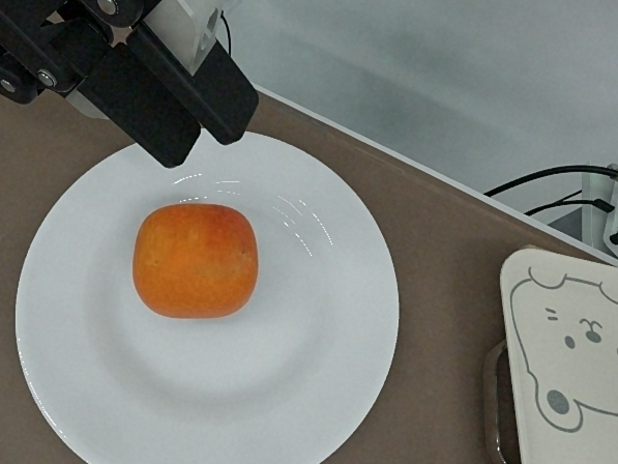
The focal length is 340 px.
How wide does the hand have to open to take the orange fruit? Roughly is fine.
6 centimeters

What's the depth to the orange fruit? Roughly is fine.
17 centimeters

